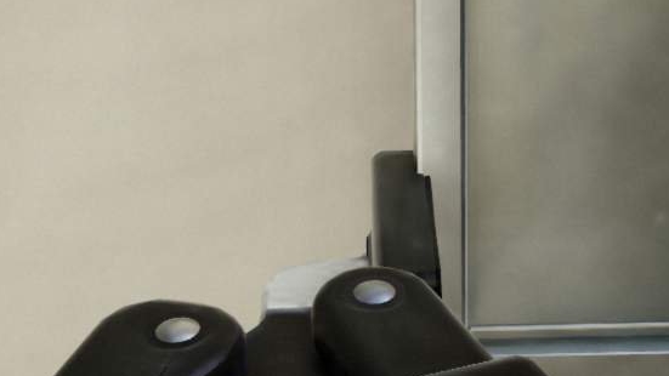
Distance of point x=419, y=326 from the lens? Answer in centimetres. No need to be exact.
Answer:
12
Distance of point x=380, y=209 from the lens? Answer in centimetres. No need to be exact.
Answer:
15
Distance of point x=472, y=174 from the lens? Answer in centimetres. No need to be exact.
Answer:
16
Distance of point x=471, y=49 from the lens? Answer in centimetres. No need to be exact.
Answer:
16
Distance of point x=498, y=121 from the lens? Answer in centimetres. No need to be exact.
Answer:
16
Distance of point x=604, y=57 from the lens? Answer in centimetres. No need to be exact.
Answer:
16
